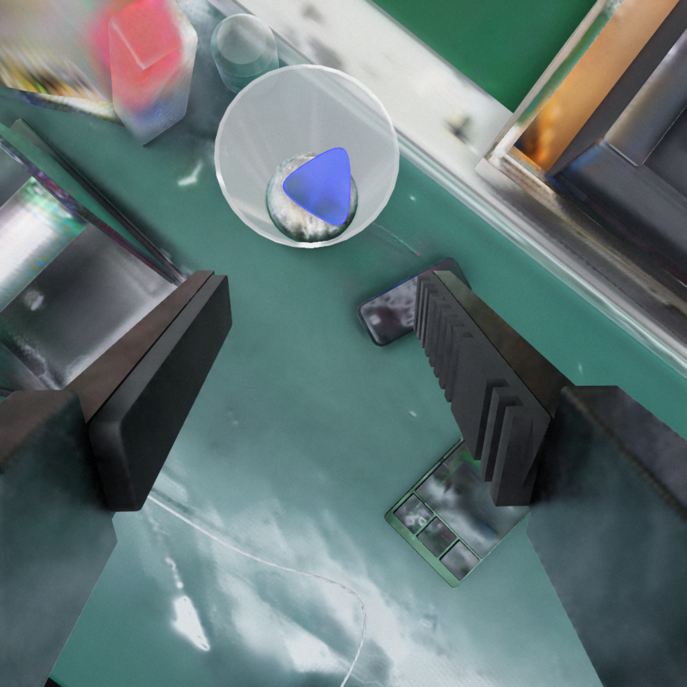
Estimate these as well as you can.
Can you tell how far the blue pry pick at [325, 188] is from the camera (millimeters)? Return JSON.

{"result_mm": 231}

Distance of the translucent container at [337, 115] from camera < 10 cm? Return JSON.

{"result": false}

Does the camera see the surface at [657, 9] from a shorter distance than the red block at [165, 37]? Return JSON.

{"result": false}

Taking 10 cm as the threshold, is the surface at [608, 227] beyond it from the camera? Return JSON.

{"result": true}

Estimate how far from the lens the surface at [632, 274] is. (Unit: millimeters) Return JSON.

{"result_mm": 223}

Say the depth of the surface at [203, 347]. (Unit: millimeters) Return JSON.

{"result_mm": 74}

